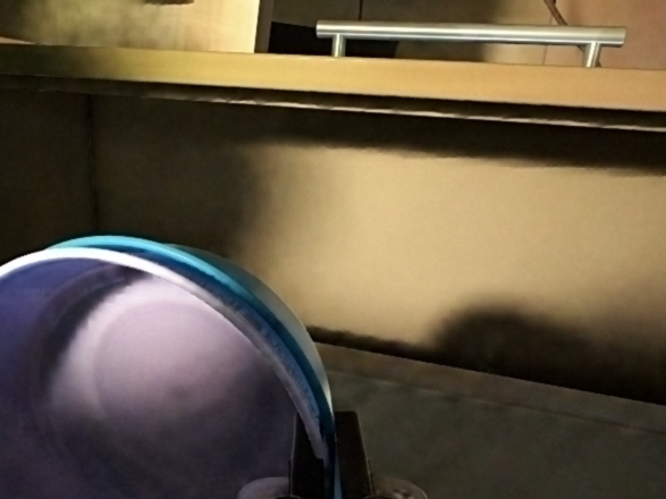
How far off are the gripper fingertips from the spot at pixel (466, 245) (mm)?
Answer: 370 mm
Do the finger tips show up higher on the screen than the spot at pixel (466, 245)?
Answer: No
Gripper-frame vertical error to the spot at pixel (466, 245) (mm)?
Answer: Down: 28 mm
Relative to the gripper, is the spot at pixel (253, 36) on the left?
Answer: Yes
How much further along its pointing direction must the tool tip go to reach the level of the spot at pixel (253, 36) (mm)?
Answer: 327 mm
